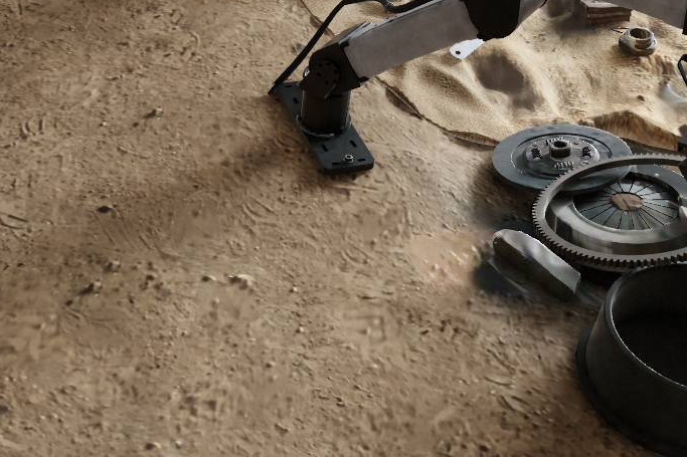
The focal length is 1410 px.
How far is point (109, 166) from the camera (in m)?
1.771
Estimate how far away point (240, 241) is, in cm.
168.9
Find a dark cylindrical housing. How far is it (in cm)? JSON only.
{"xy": [679, 344], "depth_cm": 160.9}
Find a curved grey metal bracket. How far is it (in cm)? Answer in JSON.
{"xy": [523, 250], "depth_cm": 168.1}
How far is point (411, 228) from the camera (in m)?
1.735
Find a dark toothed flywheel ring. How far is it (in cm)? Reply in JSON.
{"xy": [579, 255], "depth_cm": 160.7}
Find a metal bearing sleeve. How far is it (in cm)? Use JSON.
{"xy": [630, 42], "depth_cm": 205.2}
